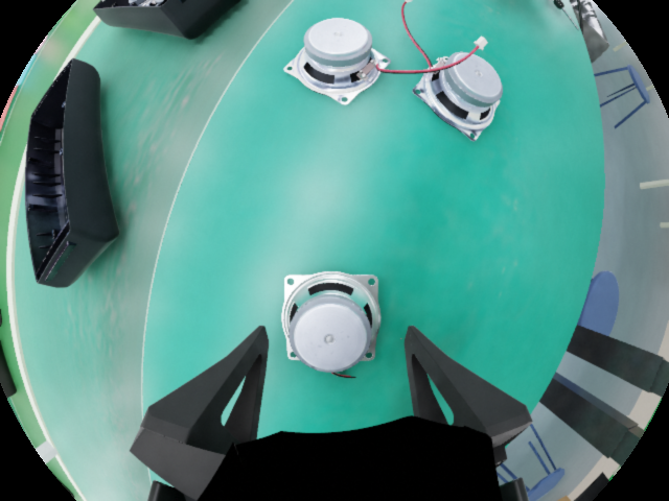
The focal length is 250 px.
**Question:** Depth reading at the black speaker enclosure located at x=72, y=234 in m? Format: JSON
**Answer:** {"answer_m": 0.10}

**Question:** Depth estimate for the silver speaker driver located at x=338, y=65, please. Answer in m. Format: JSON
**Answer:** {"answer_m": 0.13}

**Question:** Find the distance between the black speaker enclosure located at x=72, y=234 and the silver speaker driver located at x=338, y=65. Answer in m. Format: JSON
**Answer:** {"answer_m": 0.21}

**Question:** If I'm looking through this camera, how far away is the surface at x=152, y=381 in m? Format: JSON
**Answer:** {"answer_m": 0.17}

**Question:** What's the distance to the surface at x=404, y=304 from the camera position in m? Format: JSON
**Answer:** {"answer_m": 0.16}

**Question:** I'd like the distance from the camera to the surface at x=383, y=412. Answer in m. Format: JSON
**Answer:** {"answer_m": 0.17}

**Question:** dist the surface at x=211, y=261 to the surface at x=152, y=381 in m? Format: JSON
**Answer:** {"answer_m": 0.15}

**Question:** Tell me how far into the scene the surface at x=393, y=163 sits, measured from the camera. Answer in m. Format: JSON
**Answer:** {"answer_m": 0.16}

